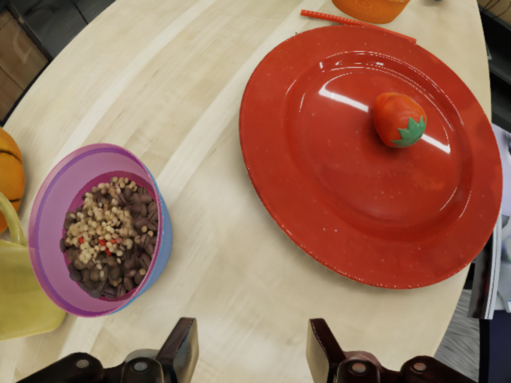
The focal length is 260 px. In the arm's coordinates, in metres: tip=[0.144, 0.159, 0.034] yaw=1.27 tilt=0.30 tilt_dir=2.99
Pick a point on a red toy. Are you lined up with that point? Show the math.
Red toy: pixel (401, 110)
Going straight down, the gripper lands at: (258, 310)
Offset right in the image ≈ 0.110 m
Offset up in the image ≈ 0.137 m
Image right, in the arm's axes = (cos(yaw), sin(yaw)) = (cos(1.27), sin(1.27)) = (0.296, 0.955)
Image up, in the arm's axes = (-sin(yaw), cos(yaw)) = (-0.955, 0.296)
Move = offset right × image right + offset up × image up = 0.110 × (0.296, 0.955) + 0.137 × (-0.955, 0.296) = (-0.098, 0.146) m
Goal = tip + move = (0.144, 0.159) + (-0.098, 0.146) = (0.046, 0.305) m
Distance to move = √((-0.098)² + 0.146²) = 0.176 m
Lined up (within 0.02 m)? 0.176 ≥ 0.02, so no
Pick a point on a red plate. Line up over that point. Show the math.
Red plate: pixel (338, 168)
Going straight down, the gripper lands at: (258, 310)
Offset right in the image ≈ 0.065 m
Offset up in the image ≈ 0.107 m
Image right, in the arm's axes = (cos(yaw), sin(yaw)) = (cos(1.27), sin(1.27)) = (0.296, 0.955)
Image up, in the arm's axes = (-sin(yaw), cos(yaw)) = (-0.955, 0.296)
Move = offset right × image right + offset up × image up = 0.065 × (0.296, 0.955) + 0.107 × (-0.955, 0.296) = (-0.083, 0.094) m
Goal = tip + move = (0.144, 0.159) + (-0.083, 0.094) = (0.061, 0.253) m
Distance to move = √((-0.083)² + 0.094²) = 0.125 m
Lined up already (within 0.02 m)? 0.125 ≥ 0.02, so no
